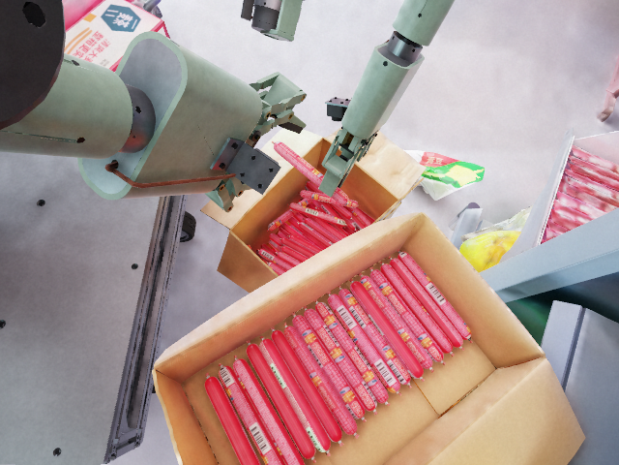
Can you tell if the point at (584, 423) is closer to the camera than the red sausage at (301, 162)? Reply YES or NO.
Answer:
YES
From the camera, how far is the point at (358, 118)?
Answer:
42.3 cm
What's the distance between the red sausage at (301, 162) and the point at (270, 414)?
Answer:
33.6 cm
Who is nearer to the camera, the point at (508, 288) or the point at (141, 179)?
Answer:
the point at (141, 179)
